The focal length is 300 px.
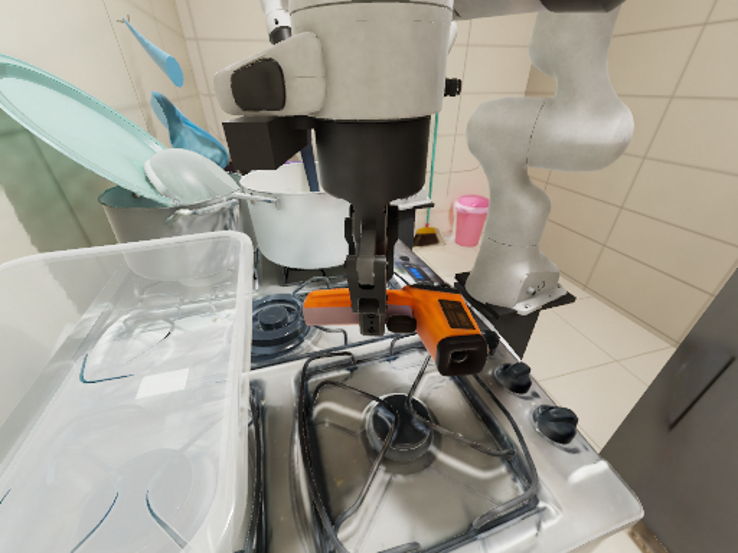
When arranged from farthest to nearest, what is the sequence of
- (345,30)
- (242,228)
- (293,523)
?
(242,228)
(293,523)
(345,30)

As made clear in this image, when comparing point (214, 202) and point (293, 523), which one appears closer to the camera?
point (293, 523)

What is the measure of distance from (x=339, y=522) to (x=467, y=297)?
537 mm

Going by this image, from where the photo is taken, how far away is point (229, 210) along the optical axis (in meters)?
0.578

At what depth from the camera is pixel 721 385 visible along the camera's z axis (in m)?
0.729

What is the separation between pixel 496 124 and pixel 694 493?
3.621ft

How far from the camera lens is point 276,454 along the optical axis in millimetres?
338

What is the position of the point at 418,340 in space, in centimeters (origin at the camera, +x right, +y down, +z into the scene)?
(8.0, 10.3, 48.8)

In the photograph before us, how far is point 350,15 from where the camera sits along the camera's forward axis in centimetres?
13.6

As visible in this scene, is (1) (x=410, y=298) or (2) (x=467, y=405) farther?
(2) (x=467, y=405)

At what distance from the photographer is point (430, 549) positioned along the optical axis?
269mm

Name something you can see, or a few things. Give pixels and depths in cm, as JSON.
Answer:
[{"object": "round teal plastic tray", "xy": [110, 149], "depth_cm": 52.8}, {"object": "orange infrared thermometer", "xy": [421, 313], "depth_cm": 25.4}]

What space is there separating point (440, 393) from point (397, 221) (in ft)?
0.945

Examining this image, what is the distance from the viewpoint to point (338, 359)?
45.5 cm

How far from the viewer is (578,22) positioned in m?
0.427

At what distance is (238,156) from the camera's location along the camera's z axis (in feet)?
0.567

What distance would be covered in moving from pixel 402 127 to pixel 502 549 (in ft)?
1.153

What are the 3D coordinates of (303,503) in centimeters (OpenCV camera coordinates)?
(-6.4, 22.2, 29.9)
